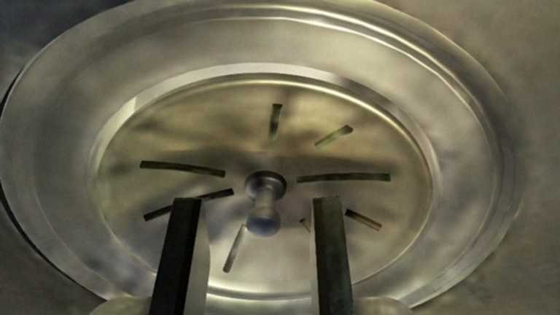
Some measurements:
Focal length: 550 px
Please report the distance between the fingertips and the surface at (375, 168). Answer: 0.031 m
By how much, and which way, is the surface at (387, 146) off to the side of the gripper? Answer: Right: 0.030 m
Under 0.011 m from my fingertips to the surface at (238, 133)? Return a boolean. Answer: False
